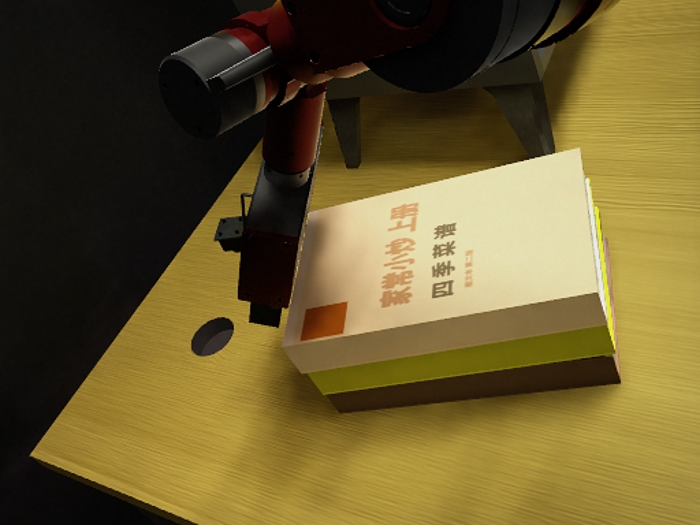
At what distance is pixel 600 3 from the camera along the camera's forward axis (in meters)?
0.299

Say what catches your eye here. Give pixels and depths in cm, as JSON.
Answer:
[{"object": "dark book", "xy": [537, 383], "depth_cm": 70.4}, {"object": "cream book", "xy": [498, 268], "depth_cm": 66.4}, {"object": "yellow green book", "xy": [424, 368], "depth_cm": 70.7}]

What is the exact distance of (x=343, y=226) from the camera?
77.9cm

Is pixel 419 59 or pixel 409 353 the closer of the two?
pixel 419 59

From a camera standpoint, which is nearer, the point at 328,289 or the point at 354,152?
the point at 328,289

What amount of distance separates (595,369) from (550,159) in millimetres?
188

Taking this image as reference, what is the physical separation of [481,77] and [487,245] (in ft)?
0.753

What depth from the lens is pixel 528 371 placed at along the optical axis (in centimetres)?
69.2

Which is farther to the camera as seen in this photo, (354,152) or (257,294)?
(354,152)

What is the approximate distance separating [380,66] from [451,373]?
0.450 meters

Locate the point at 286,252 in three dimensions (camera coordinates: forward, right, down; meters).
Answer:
(0.634, -0.049, -0.008)

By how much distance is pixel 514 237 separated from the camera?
68.0 centimetres

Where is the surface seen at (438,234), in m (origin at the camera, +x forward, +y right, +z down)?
(0.719, 0.077, -0.025)

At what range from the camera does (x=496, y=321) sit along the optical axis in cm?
64.7

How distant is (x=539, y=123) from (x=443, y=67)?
631 mm

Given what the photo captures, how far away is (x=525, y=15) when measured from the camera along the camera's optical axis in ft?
0.872

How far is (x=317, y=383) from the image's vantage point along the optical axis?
0.744 meters

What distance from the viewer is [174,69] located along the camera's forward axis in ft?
1.663
